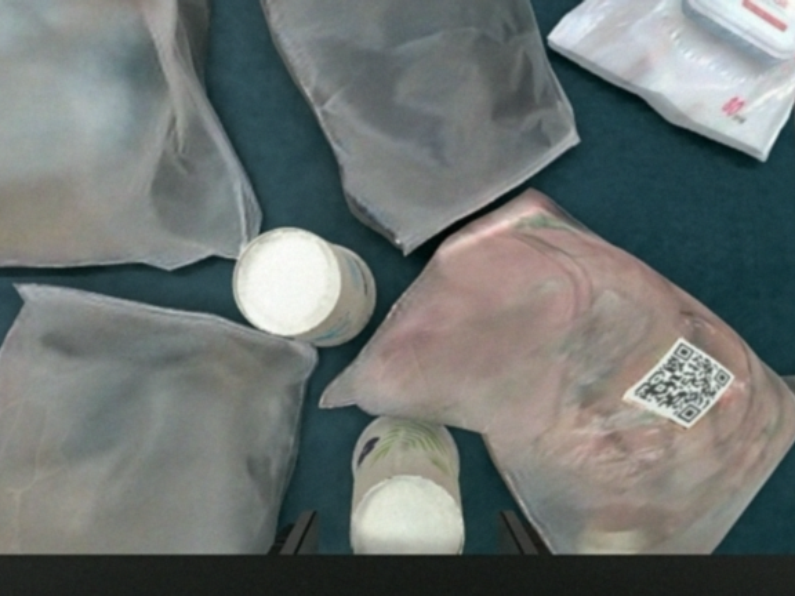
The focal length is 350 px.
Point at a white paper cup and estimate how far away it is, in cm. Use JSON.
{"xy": [319, 301], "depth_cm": 17.0}
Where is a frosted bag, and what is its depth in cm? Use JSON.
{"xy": [512, 353], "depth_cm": 20.3}
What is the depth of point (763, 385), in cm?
19.3
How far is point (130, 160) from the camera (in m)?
0.217
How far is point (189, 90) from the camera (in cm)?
23.0
